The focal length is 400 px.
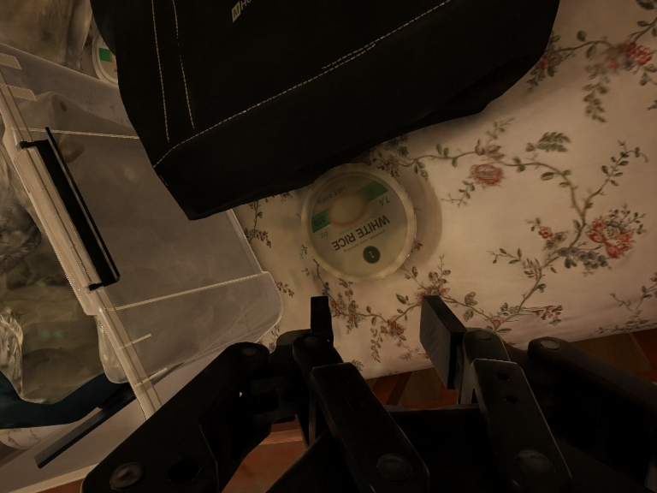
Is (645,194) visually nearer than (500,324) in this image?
Yes

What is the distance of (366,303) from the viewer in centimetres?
47.0

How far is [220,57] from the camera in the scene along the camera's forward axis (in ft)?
1.121

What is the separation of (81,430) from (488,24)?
1.927 feet

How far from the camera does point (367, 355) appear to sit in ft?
1.608

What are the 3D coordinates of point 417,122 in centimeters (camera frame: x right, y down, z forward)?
(7.9, -10.9, 35.3)

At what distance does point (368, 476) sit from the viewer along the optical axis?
0.068 metres

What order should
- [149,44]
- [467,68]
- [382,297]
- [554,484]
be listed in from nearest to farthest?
1. [554,484]
2. [467,68]
3. [149,44]
4. [382,297]

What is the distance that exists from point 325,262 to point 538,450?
0.369 metres

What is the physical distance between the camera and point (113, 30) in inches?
16.03

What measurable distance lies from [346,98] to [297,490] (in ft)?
0.944

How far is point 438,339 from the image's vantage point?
0.149m

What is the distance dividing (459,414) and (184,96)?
1.132 feet

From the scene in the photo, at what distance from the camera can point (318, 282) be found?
513 millimetres

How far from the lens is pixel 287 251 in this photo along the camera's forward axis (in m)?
0.530

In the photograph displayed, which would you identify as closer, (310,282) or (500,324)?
(500,324)

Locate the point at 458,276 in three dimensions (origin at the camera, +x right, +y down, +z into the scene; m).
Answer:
(0.134, 0.030, 0.412)
